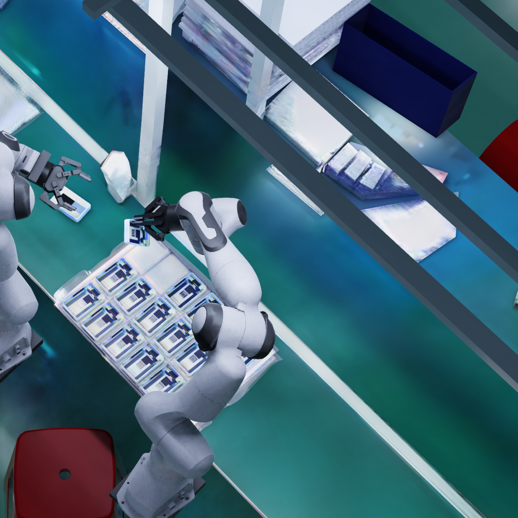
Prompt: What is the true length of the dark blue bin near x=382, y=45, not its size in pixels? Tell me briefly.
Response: around 0.4 metres

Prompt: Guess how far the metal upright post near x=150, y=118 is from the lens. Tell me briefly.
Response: 4.4 metres from the camera.

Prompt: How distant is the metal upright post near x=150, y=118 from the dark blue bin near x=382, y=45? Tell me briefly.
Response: Somewhere around 1.0 metres.

